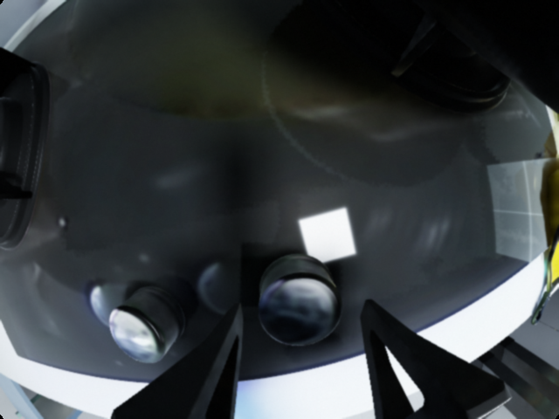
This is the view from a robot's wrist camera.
Distance (the surface at column 304, row 66, the stove pan support at column 410, row 54) = 7 cm
sensor-to-surface at column 436, row 233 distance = 14 cm
deeper of the stove knob at column 286, row 315 and the surface at column 383, row 407 = the stove knob at column 286, row 315
the stove pan support at column 410, row 54 depth (from camera) = 10 cm
sensor-to-surface at column 299, row 213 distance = 14 cm
sensor-to-surface at column 203, row 253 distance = 14 cm
distance the stove knob at column 286, row 315 to the surface at column 436, row 233 = 11 cm
the surface at column 304, row 66 camera range = 13 cm
